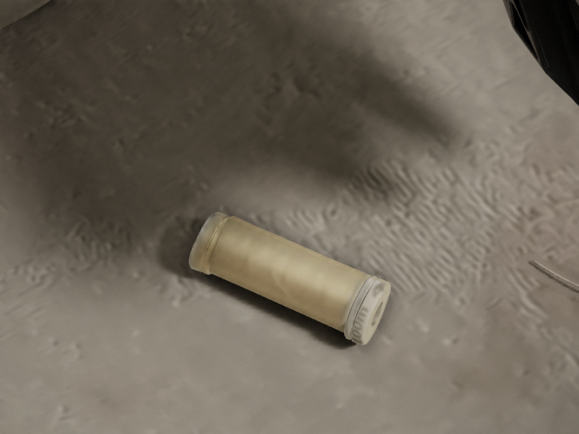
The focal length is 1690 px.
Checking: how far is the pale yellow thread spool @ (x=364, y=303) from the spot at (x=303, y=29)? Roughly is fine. Best guess: 9 cm.
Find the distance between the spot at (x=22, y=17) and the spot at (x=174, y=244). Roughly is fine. About 9 cm apart.
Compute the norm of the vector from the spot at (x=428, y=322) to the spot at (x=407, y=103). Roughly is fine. Roughly 6 cm.
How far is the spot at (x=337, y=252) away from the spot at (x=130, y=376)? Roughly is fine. 7 cm
